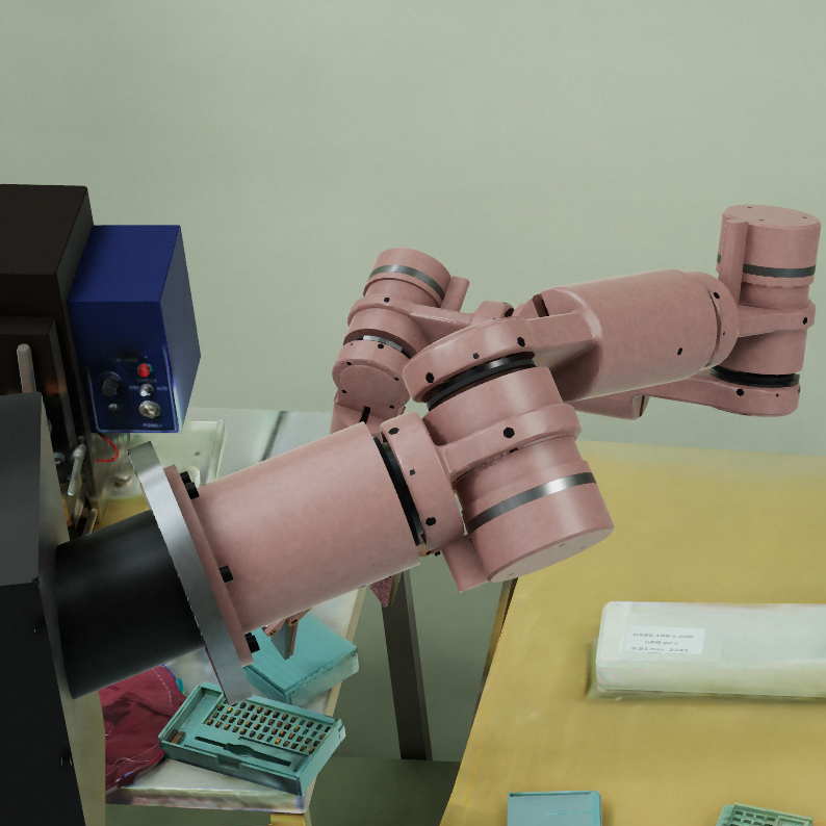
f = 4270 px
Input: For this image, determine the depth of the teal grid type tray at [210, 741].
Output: 3.14 metres
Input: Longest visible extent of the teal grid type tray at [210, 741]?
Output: 0.12 metres
